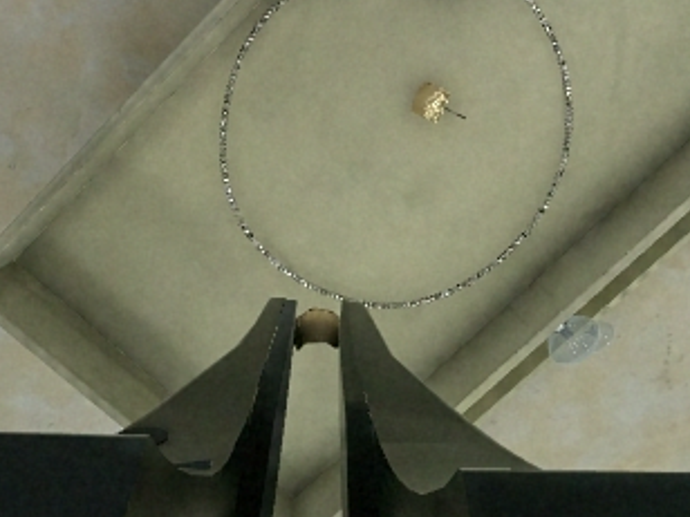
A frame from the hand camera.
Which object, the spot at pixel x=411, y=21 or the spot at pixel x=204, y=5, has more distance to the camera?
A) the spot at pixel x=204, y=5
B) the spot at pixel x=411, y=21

A

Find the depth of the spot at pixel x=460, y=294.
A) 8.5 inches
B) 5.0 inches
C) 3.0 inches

A

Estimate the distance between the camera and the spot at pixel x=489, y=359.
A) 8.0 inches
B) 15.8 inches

A

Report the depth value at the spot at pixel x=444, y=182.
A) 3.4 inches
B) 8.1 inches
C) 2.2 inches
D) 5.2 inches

B

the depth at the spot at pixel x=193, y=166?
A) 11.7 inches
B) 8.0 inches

B

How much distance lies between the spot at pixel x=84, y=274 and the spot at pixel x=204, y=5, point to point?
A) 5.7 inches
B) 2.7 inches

A

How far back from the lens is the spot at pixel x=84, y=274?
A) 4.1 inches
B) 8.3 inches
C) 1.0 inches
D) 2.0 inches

B

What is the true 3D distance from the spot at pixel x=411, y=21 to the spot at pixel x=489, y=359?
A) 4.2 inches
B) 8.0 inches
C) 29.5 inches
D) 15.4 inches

A

